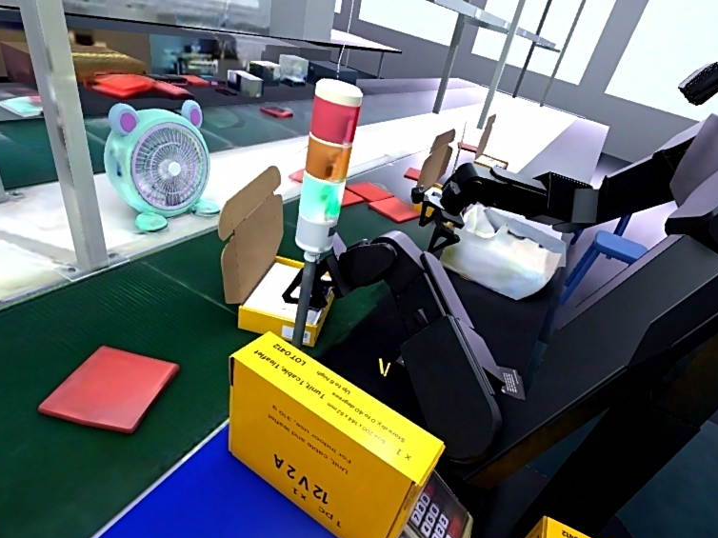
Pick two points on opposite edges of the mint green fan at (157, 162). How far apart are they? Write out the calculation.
Real size ≈ 23.6 cm
Endpoints: (147, 109), (168, 217)
Size in the image = √((168 − 147)² + (217 − 109)²) = 110 px
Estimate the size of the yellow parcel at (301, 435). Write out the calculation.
Real size ≈ 20.1 cm
Endpoints: (230, 390), (414, 507)
Size in the image = √((414 − 230)² + (507 − 390)²) = 218 px
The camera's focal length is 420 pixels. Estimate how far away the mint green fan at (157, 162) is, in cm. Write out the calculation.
Depth = focal length × real size / size in the image = 420 × 23.6 / 110 = 90.1 cm
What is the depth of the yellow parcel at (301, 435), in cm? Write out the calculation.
Depth = focal length × real size / size in the image = 420 × 20.1 / 218 = 38.7 cm
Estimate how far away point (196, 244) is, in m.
0.968
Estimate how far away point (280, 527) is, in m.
0.412
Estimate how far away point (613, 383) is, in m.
0.400
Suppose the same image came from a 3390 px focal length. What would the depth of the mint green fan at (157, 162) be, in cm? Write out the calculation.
Depth = focal length × real size / size in the image = 3390 × 23.6 / 110 = 727.3 cm
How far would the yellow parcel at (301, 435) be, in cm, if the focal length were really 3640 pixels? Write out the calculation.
Depth = focal length × real size / size in the image = 3640 × 20.1 / 218 = 335.6 cm
